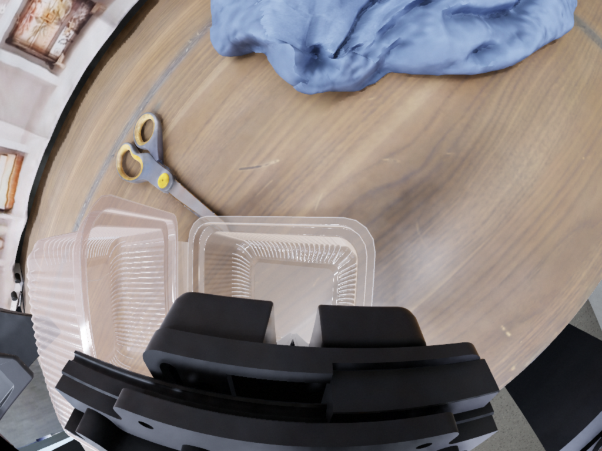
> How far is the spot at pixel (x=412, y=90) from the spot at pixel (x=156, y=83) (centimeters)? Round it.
roughly 30cm
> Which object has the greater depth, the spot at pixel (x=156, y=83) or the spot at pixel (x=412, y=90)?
the spot at pixel (x=156, y=83)
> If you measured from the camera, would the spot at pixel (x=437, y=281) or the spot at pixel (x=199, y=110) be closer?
the spot at pixel (x=437, y=281)
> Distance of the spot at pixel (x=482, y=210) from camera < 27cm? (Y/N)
Y
